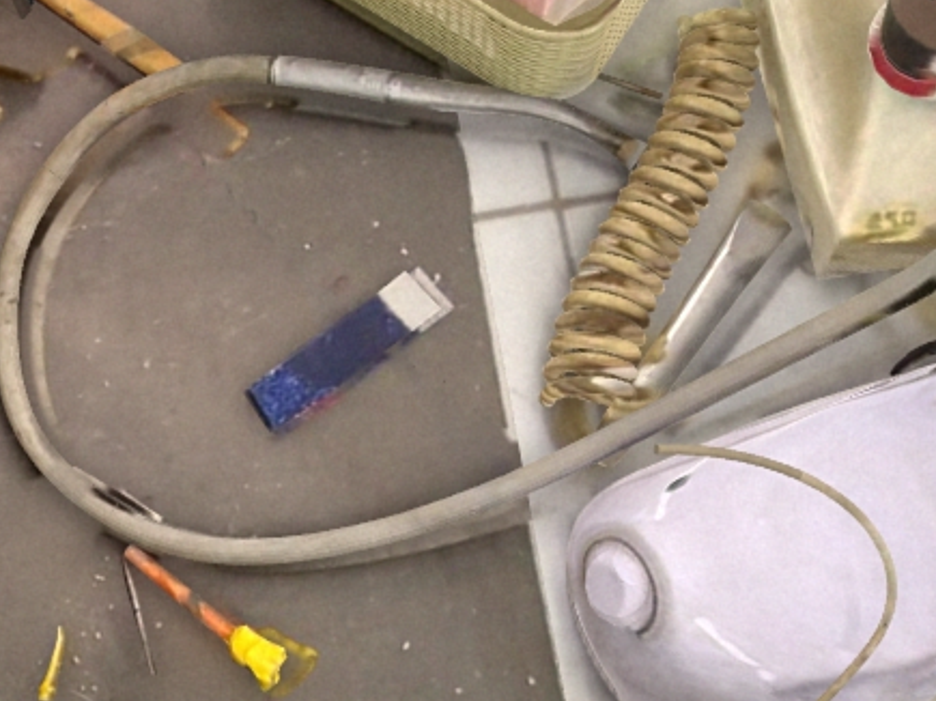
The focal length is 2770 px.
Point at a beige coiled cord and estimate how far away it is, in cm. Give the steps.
Position in the image: (713, 69)
Endpoints: (578, 398), (733, 8)
Size in pixels = sqrt((733 - 578)**2 + (398 - 8)**2) = 420 px
Actual size ~ 15.8 cm
Distance from the camera = focal length * actual size / size in pixels = 2770 * 15.8 / 420 = 104.2 cm
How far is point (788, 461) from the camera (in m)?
0.90
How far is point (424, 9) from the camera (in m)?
1.01
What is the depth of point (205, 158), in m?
1.05
